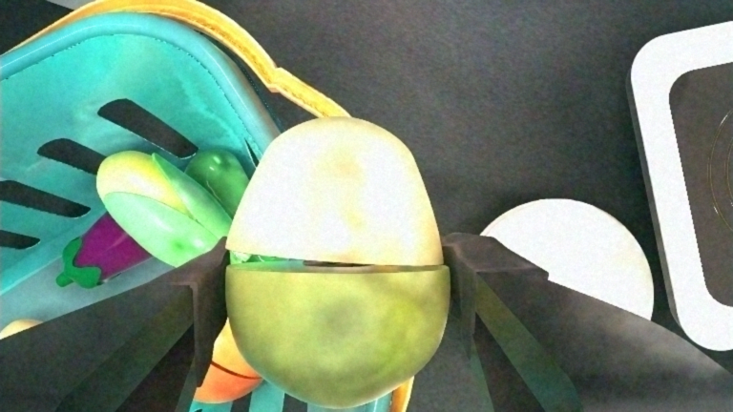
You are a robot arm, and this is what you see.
The distance between the lens and the green toy vegetable at x=158, y=198 is 26.1 centimetres.
distance from the point at x=481, y=282 to the green toy vegetable at x=158, y=198 is roughly 18.7 centimetres
The estimated depth of the point at x=116, y=140 from the camera is 26.7 centimetres.
Between the point at x=7, y=68 and the point at x=577, y=239, the nearer to the camera turns out to be the point at x=7, y=68.
The photo places the point at x=684, y=290 at a depth of 28.0 centimetres.
The estimated distance from the point at x=684, y=290 to the point at x=466, y=167 is 12.0 centimetres.
The depth of the point at x=721, y=301 is 27.9 centimetres.
From the viewpoint of this photo, the point at x=481, y=282 is 11.2 centimetres away.
